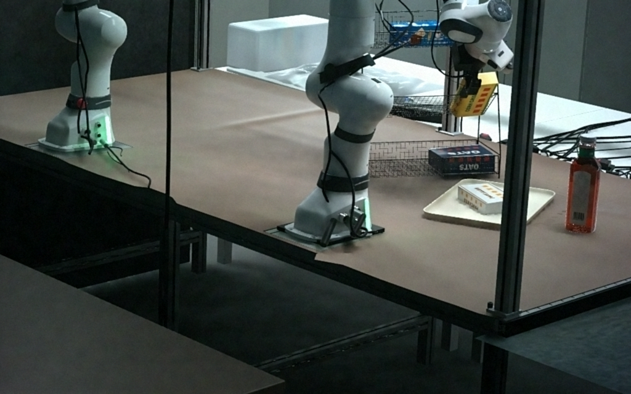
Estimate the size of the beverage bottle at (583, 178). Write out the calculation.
Physical span ≈ 22.9 cm
Endpoints: (579, 232), (587, 141)
Apparent span = √((587 − 579)² + (232 − 141)²) = 91 px
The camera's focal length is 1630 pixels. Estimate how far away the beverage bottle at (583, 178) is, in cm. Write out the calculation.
Depth = focal length × physical span / apparent span = 1630 × 22.9 / 91 = 410.2 cm
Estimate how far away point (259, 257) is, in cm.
615.6
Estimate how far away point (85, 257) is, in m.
5.550
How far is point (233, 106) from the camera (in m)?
5.253
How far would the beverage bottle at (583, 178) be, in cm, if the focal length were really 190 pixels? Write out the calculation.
Depth = focal length × physical span / apparent span = 190 × 22.9 / 91 = 47.8 cm
